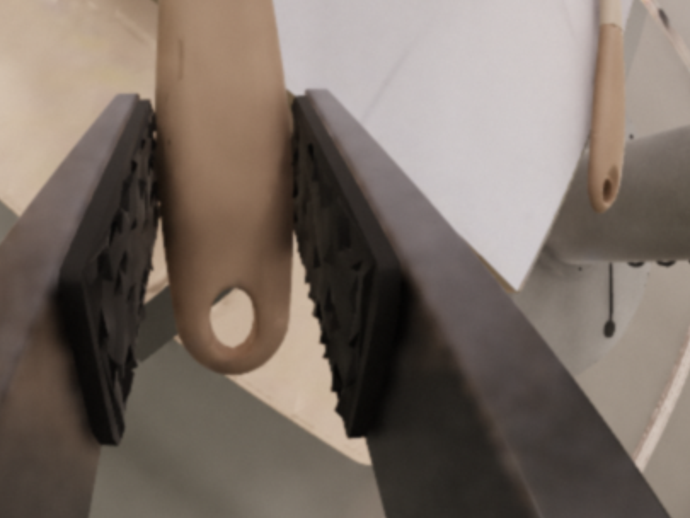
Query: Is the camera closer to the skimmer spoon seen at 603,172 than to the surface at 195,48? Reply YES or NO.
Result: NO
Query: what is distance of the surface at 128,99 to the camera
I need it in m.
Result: 0.076 meters or so.
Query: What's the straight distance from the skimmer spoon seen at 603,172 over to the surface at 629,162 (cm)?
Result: Just about 36.7 centimeters.
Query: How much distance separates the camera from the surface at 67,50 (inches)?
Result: Somewhere near 8.0 inches.
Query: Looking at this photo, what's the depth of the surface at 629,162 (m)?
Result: Depth: 0.591 meters.
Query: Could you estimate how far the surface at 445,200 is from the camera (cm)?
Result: 25.8 centimeters.
